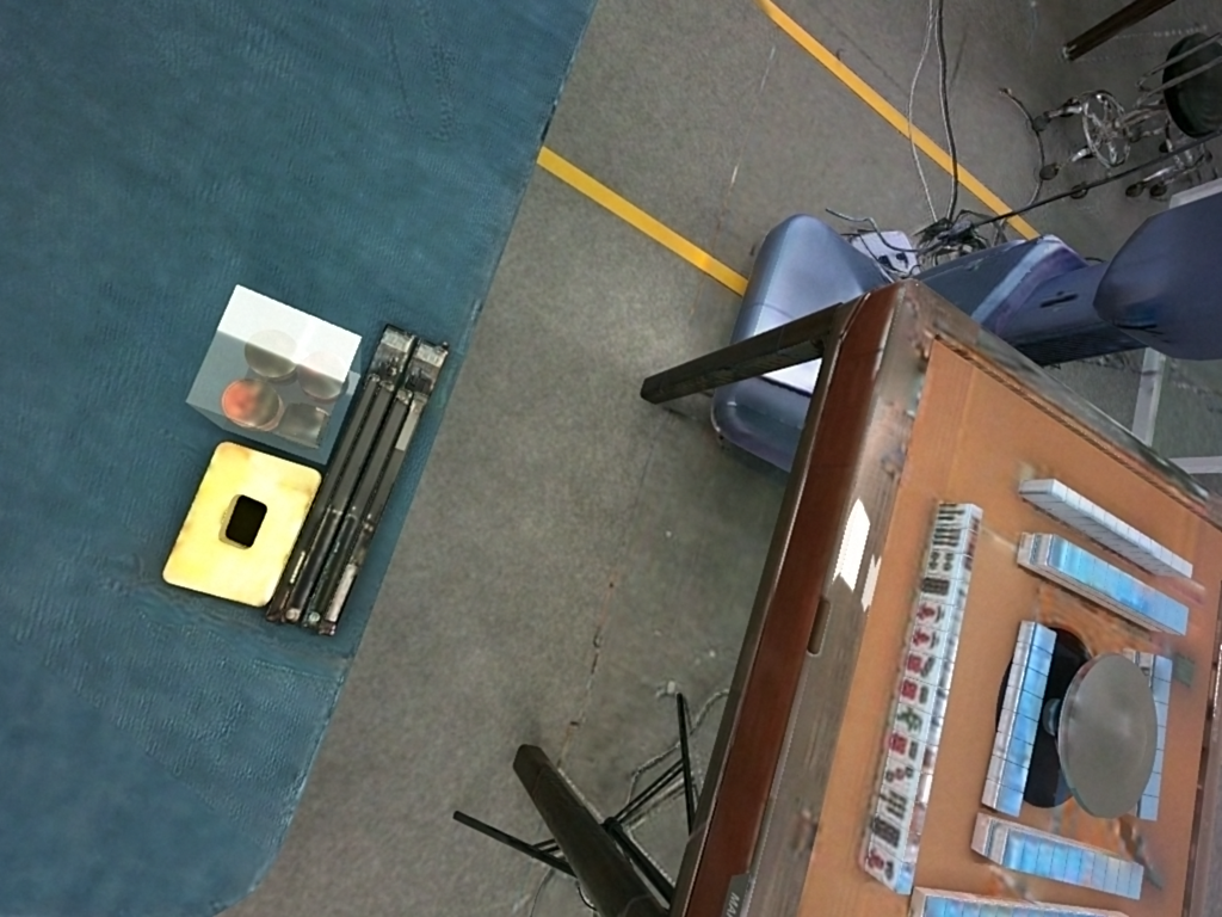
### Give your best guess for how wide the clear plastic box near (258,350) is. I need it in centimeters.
~10.7 centimetres

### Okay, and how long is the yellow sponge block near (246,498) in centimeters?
~10.8 centimetres

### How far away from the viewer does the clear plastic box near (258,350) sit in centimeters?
~38.4 centimetres

